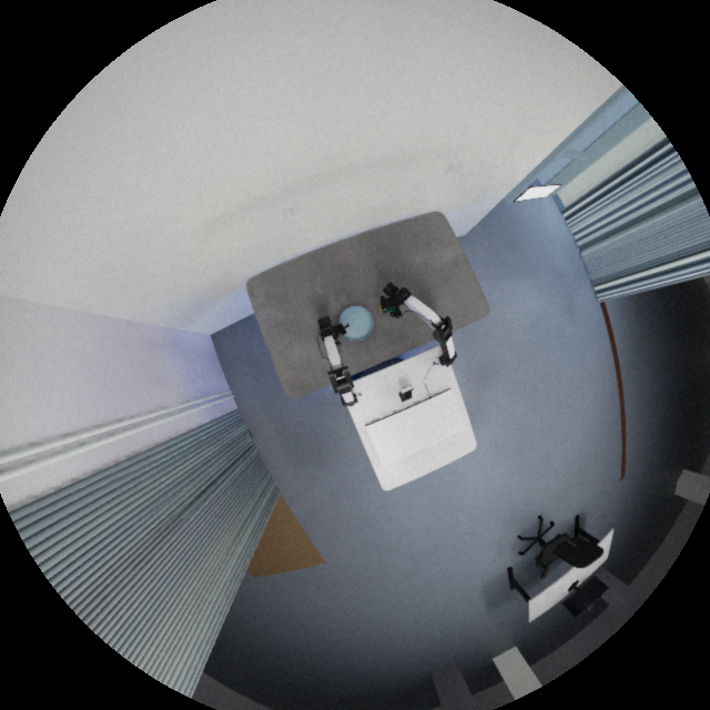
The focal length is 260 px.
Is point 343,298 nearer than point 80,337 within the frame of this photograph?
No

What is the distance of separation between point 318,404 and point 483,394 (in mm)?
1537

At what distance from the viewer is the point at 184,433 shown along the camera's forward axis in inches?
49.38

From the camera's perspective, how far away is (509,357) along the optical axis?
2.31 meters

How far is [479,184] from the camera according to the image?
4.165 ft

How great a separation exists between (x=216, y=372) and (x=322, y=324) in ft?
4.36

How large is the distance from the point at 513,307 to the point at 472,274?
3.858 ft

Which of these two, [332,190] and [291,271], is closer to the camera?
[332,190]

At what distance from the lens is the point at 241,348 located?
2173mm

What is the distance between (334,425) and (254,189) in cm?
189.4

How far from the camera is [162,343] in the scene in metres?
1.37

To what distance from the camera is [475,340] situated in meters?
2.29

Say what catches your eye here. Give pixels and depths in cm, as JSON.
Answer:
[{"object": "blue plate", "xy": [358, 321], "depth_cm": 147.6}]

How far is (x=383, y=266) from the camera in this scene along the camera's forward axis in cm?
149.3

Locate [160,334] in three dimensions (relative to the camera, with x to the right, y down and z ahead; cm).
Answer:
(-126.1, -13.3, 137.3)

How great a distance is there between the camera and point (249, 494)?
1608 millimetres

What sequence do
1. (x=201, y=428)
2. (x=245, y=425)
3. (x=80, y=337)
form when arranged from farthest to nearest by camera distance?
(x=245, y=425)
(x=201, y=428)
(x=80, y=337)

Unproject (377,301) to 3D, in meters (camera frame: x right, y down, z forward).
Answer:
(0.131, -0.310, 1.488)
